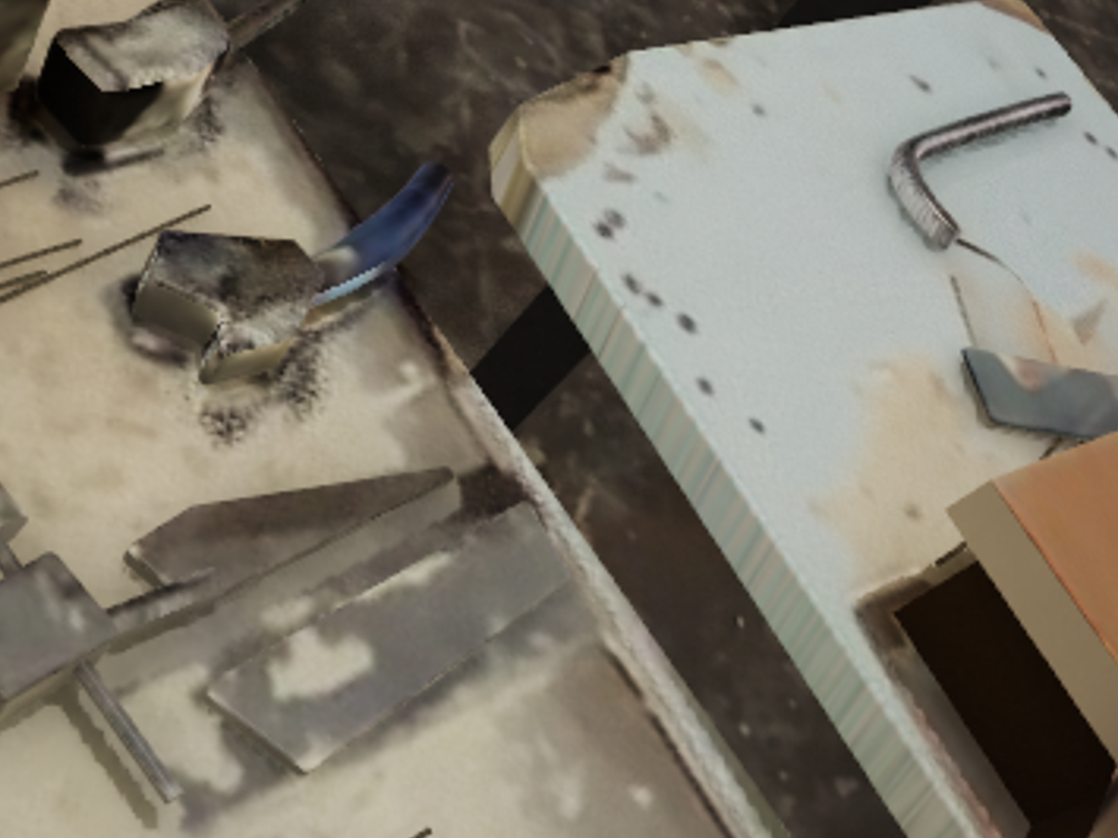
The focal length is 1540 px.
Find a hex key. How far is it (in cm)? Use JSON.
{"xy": [1025, 111], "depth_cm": 46.9}
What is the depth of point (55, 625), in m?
0.284
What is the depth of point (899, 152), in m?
0.427
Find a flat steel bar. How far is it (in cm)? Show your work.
Location: (322, 685)
Endpoints: (362, 595), (418, 692)
Size in the image = sqrt((418 - 362)^2 + (692 - 595)^2) = 112 px
True size: about 2.4 cm
Distance from the camera = focal length * true size / size in the image = 1540 * 2.4 / 112 = 33.0 cm
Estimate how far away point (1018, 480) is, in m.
0.305
